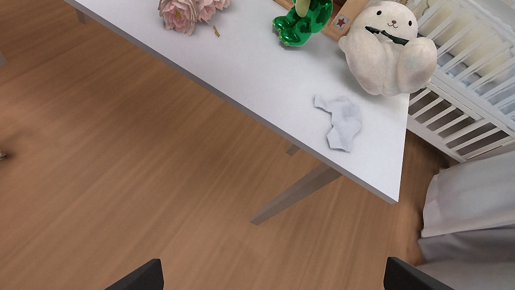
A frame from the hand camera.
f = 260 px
In the approach direction, what's the distance between the fingertips and point (335, 144) (centimeters)? Just the number. 41.4
Sideways, where's point (335, 144) compared to the fingertips (centimeters)? Just the number. Positive means right. 13.9
